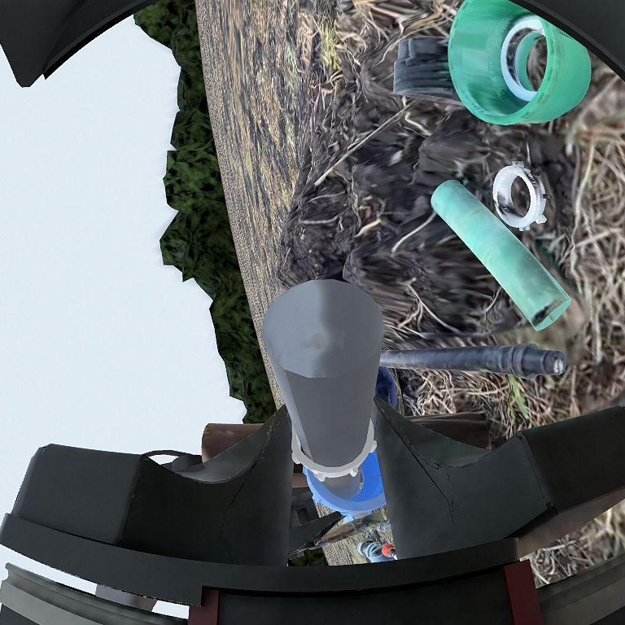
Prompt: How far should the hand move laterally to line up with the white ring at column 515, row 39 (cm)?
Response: Right 9.7 cm.

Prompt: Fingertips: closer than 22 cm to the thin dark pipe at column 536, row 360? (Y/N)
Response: Y.

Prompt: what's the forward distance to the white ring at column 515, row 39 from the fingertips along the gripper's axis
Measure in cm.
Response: Roughly 9.3 cm.

